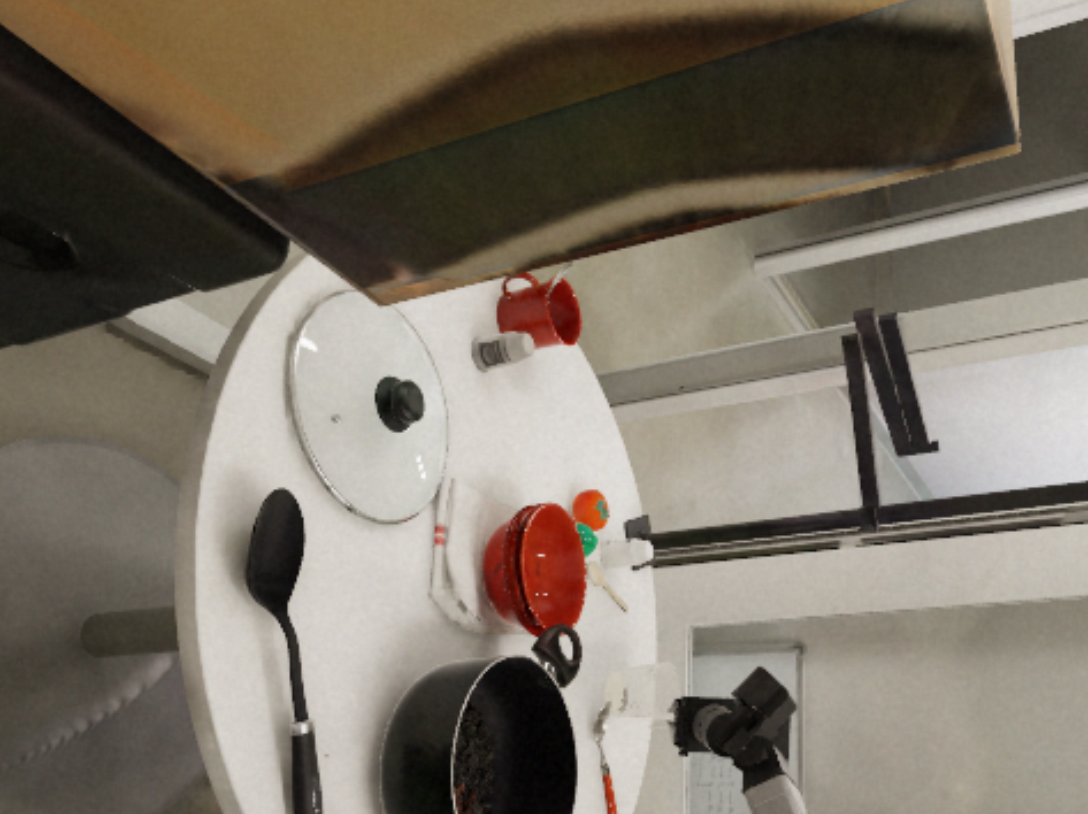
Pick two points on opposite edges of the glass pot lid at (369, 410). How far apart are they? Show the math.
Actual size ≈ 24.4 cm
Endpoints: (331, 294), (406, 521)
Size in the image = √((406 - 331)² + (521 - 294)²) = 239 px
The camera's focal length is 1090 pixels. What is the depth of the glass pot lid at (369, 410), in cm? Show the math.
Depth = focal length · actual size / size in the image = 1090 · 24.4 / 239 = 111.3 cm
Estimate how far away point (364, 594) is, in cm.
112.2
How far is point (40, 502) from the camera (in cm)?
157.4
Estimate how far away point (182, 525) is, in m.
0.942
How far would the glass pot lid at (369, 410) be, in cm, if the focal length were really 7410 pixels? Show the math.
Depth = focal length · actual size / size in the image = 7410 · 24.4 / 239 = 756.5 cm
